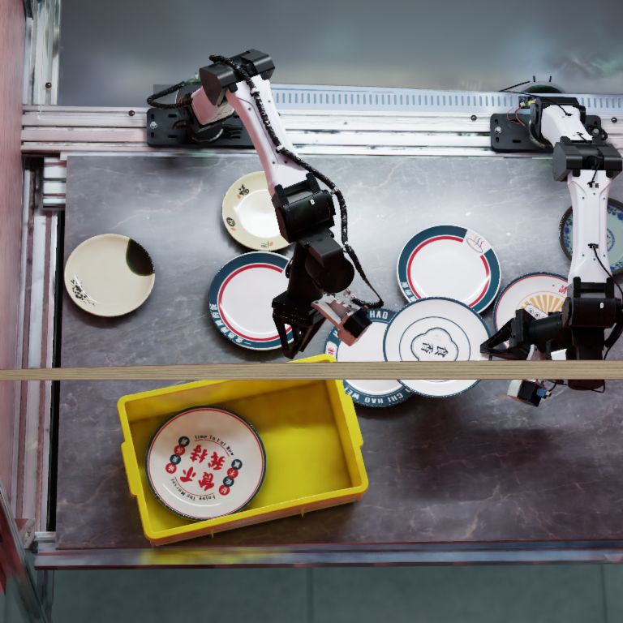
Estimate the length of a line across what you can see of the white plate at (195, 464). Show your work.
Actual size ~ 19.6 cm
Edge pixels: (146, 476), (264, 447)
Apparent size = sqrt((264 - 146)**2 + (476 - 447)**2) = 122 px
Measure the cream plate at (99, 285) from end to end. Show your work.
Actual size ~ 15.1 cm
Edge pixels: (78, 306), (140, 244)
Apparent size = sqrt((140 - 78)**2 + (306 - 244)**2) = 88 px
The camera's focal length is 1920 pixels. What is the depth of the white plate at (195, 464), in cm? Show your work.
Depth = focal length * actual size / apparent size = 1920 * 19.6 / 122 = 308.5 cm
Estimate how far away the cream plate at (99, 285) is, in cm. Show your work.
Depth = focal length * actual size / apparent size = 1920 * 15.1 / 88 = 329.5 cm
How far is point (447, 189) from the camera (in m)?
3.383
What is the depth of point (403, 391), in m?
3.221
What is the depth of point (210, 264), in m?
3.284
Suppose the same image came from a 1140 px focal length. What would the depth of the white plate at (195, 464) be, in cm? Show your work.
Depth = focal length * actual size / apparent size = 1140 * 19.6 / 122 = 183.1 cm
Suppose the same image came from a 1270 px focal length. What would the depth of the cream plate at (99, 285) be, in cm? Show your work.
Depth = focal length * actual size / apparent size = 1270 * 15.1 / 88 = 217.9 cm
